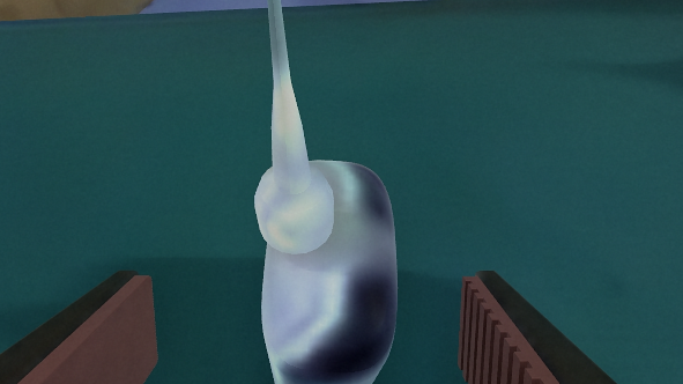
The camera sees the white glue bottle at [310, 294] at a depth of 94 millimetres.
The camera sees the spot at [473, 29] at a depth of 234 millimetres.
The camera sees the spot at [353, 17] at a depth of 238 millimetres.
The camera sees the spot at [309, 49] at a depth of 225 millimetres.
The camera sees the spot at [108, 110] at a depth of 203 millimetres.
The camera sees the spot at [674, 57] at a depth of 224 millimetres.
